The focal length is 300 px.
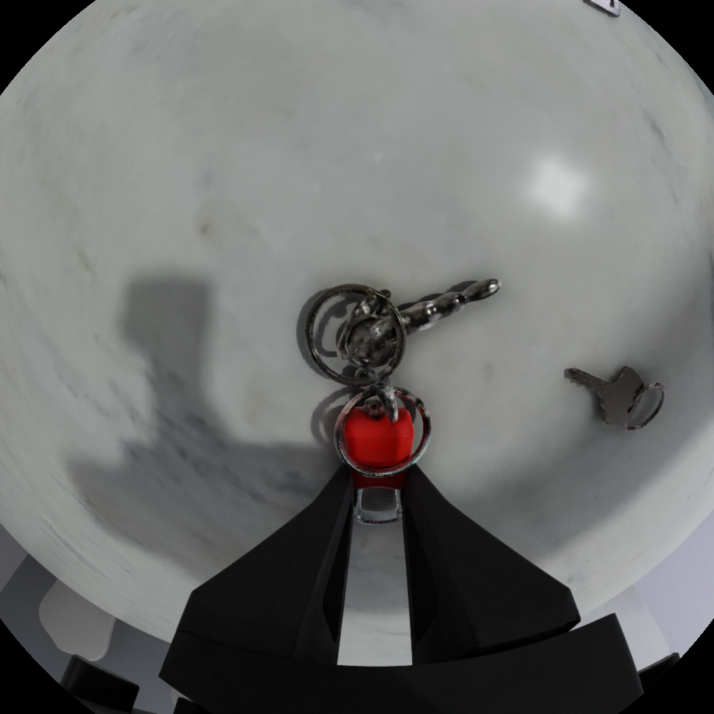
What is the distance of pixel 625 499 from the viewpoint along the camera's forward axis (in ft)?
0.38

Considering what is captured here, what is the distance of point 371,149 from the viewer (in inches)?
2.73

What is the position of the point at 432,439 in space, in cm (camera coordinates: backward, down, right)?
(-10.2, 2.9, 2.6)

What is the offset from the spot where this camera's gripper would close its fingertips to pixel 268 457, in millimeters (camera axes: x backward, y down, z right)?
(-3, -4, -42)

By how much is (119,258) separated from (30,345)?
0.337ft

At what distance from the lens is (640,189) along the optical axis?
6.2cm

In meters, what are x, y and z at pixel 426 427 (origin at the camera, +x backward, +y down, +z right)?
(-0.090, 0.021, 0.021)

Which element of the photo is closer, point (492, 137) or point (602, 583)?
point (492, 137)

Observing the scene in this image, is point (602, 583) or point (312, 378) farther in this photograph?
point (602, 583)

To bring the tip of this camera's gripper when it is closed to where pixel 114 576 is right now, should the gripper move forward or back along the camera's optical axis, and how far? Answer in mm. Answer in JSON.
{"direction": "forward", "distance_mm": 107}

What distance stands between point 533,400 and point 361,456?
0.06 m

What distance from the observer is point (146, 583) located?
0.641 feet

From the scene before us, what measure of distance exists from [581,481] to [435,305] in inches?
4.61

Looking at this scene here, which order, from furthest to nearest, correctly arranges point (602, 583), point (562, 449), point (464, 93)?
point (602, 583) → point (562, 449) → point (464, 93)

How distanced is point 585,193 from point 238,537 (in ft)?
0.69

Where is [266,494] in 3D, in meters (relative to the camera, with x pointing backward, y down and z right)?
(-0.117, 0.059, -0.039)

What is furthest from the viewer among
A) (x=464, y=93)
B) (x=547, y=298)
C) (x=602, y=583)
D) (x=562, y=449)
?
(x=602, y=583)

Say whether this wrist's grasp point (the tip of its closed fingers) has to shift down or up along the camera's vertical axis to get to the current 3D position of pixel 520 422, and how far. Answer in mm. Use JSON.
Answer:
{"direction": "up", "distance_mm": 18}

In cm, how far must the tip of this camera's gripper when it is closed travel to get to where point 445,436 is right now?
2.7

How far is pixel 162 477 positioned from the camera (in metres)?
0.12

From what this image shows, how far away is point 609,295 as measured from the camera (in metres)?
0.08

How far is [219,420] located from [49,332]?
0.11 metres

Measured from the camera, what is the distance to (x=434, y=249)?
7.9cm

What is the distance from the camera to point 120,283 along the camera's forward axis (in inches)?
3.38

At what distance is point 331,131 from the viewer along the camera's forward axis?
0.222ft

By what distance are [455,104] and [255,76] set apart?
0.196ft

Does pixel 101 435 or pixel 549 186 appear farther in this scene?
pixel 101 435
